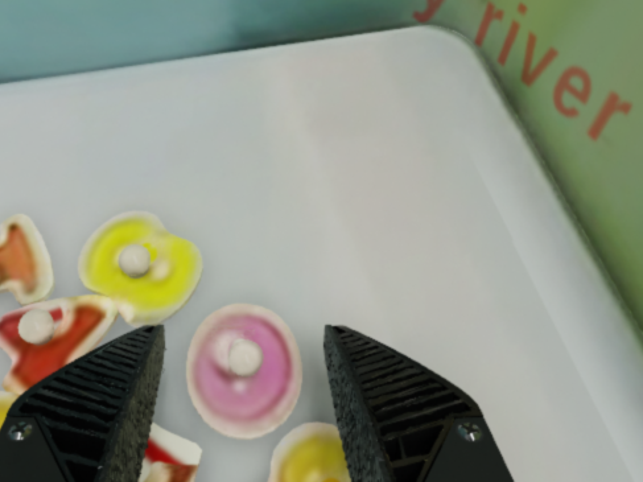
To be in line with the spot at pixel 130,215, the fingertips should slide 1.8 inches to the left.
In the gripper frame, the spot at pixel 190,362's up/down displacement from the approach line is 0.9 inches down.
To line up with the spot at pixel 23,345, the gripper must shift left.
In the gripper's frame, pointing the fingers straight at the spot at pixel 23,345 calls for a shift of 3.0 inches to the left and 0.7 inches down.
